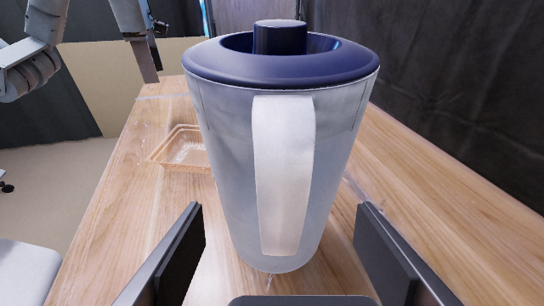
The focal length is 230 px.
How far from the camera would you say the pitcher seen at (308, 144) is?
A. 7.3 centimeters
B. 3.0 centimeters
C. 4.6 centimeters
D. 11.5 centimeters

D

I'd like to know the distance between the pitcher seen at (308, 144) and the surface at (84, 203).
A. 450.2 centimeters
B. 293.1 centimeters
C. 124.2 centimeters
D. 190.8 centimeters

D

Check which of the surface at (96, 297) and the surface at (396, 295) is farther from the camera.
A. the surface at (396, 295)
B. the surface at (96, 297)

B

